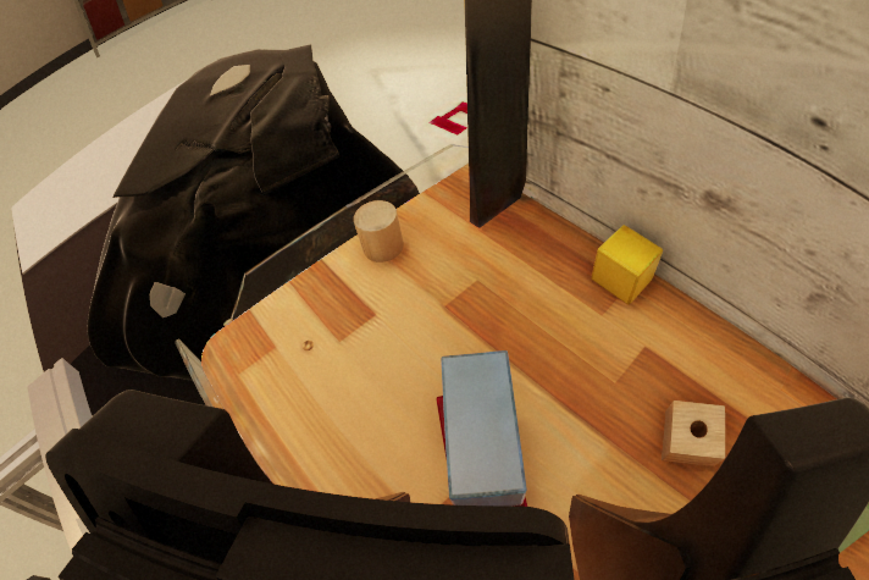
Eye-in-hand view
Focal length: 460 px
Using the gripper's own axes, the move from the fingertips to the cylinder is 7 cm left, 5 cm up and 16 cm forward.
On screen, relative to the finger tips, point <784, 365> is higher.
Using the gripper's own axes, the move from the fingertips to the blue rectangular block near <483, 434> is 0 cm left, 1 cm up and 3 cm forward.
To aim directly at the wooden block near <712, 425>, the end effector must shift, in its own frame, down.
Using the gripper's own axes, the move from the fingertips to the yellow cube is 8 cm right, 4 cm up and 13 cm forward.
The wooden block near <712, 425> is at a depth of 19 cm.
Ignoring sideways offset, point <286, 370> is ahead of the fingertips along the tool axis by 10 cm.
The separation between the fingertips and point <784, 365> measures 20 cm.
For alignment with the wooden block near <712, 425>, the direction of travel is right.
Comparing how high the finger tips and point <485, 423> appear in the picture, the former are lower.
